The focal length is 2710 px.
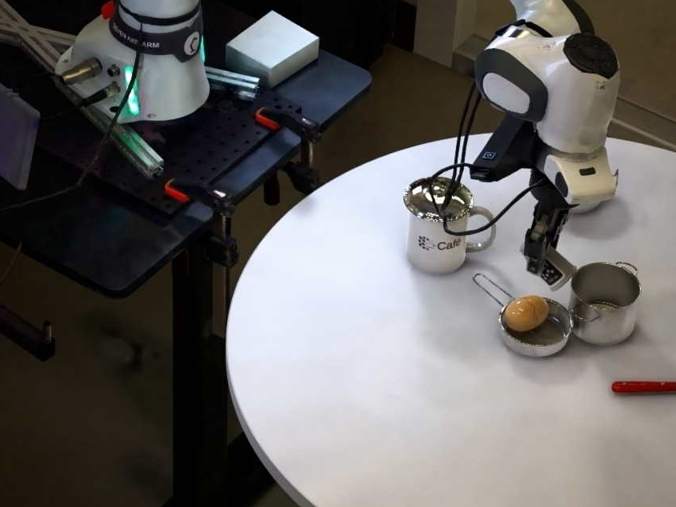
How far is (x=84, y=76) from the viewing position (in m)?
3.743

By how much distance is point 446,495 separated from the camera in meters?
3.381

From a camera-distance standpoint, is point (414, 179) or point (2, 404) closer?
point (414, 179)

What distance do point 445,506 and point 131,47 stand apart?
2.639ft

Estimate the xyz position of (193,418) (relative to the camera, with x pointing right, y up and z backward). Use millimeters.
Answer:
(-218, -249, -4081)

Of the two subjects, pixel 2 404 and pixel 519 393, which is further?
pixel 2 404

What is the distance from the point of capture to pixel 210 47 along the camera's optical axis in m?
3.987

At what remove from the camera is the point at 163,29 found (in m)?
3.681

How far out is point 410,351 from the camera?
3.575 meters

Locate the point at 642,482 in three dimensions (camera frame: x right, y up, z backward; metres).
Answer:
(0.383, -0.288, -3.415)

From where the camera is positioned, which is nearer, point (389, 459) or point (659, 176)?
point (389, 459)

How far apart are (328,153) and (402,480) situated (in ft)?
5.658

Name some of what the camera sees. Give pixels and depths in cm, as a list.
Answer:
- tall steel pot (602,321): 357.1 cm
- white box (258,51): 391.5 cm
- pan (552,325): 362.5 cm
- fork (637,387): 352.8 cm

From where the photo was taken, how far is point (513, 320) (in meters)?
3.585

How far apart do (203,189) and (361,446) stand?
1.505 ft

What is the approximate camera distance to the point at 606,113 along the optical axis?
3.323 m

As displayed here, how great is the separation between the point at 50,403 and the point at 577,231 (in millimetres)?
1134

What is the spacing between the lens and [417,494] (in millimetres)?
3379
